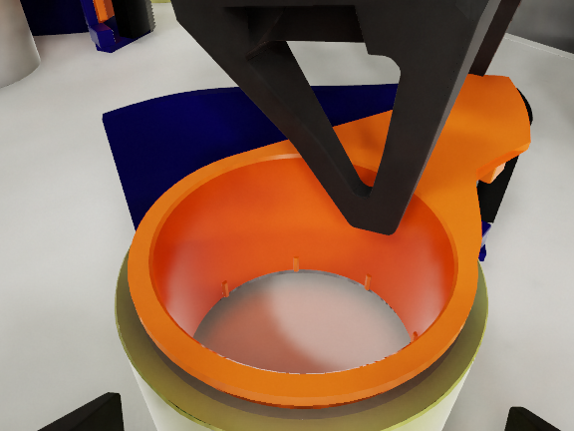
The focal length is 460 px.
Relative to the camera, pixel [444, 128] sits at a depth of 14.9 centimetres.
The estimated depth of pixel [225, 254] from the camera is 15.1 centimetres.
The distance from the camera to pixel [299, 163] is 13.9 centimetres.
Depth comparison of pixel [442, 414] and pixel [460, 41]: the farther is pixel [442, 414].
Measured from the camera, pixel [354, 34] is 9.1 centimetres away.
Judging by eye, pixel [75, 420] is 9.2 centimetres from the camera.
The actual distance between pixel [460, 41] and pixel [75, 420] is close to 9.8 centimetres.
